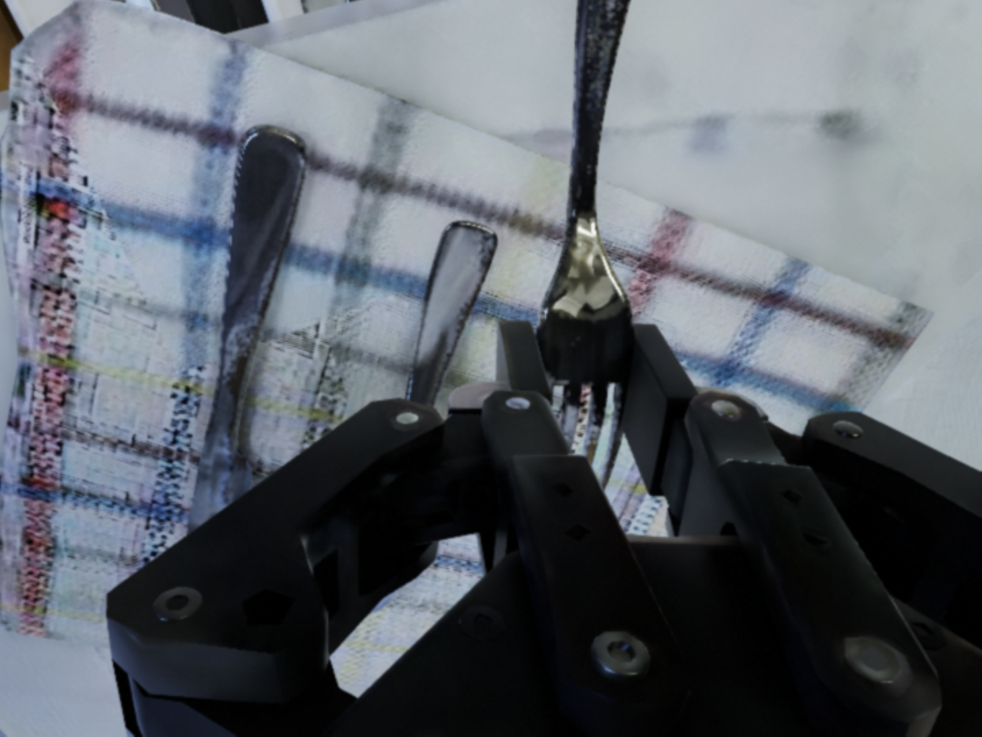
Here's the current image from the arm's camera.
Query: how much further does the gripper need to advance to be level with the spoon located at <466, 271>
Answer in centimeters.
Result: ~6.1 centimeters
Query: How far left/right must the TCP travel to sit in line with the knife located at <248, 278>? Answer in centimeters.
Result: 8.8 centimeters left
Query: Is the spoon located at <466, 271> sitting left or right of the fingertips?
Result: left
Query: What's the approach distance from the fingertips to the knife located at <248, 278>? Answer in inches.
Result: ~2.1 inches
